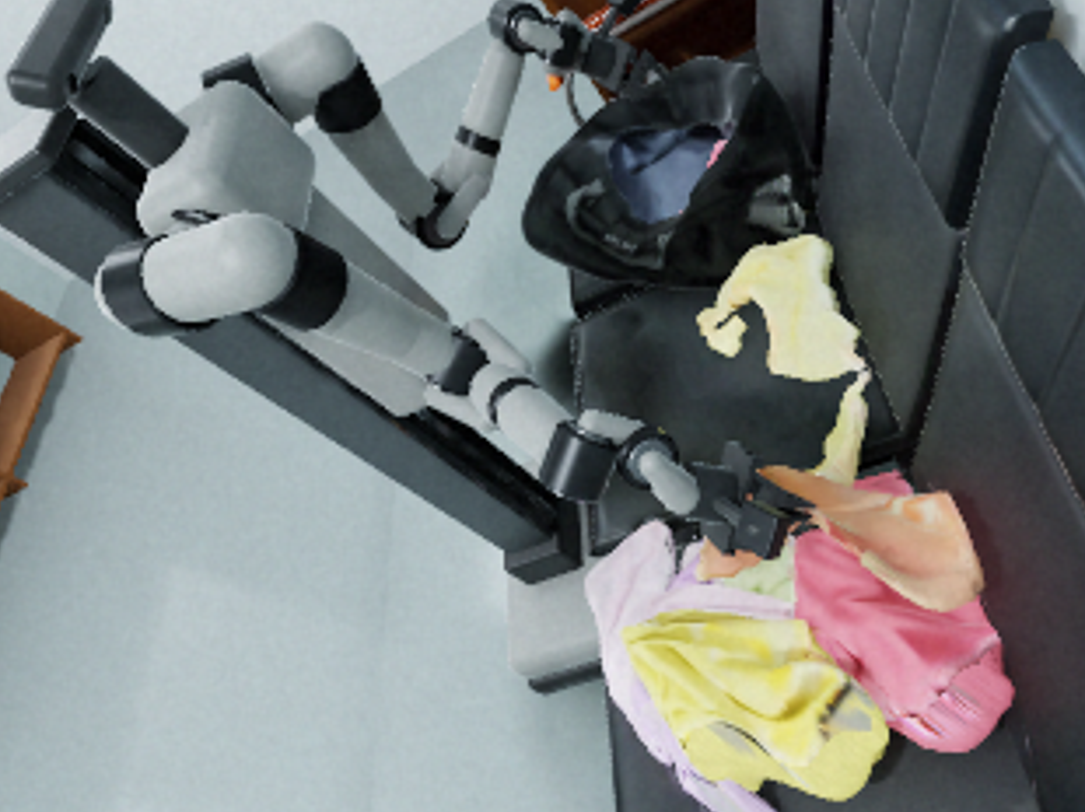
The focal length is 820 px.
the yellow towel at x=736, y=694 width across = 18.0cm
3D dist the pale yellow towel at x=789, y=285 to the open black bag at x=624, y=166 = 59.6cm
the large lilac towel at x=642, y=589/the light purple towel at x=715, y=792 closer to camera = the light purple towel
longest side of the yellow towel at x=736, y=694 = 26.6cm
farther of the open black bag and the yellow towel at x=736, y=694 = the open black bag
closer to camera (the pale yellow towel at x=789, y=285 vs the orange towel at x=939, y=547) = the orange towel
